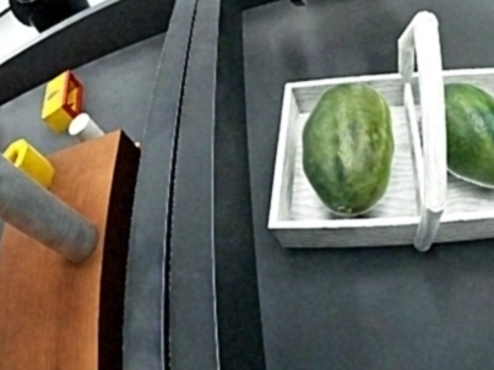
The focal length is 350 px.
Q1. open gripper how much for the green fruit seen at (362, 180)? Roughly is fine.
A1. The green fruit seen at (362, 180): about 6 cm.

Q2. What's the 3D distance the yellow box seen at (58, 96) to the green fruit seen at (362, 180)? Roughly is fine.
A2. It comes to 37 cm.

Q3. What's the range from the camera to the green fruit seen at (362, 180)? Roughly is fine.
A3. 19 cm from the camera.

